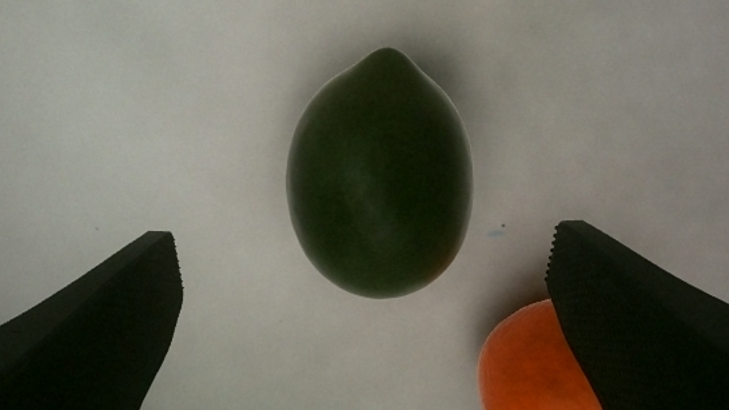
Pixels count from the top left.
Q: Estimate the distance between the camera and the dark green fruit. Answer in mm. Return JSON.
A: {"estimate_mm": 122}
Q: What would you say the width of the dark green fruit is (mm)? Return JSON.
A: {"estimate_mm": 57}
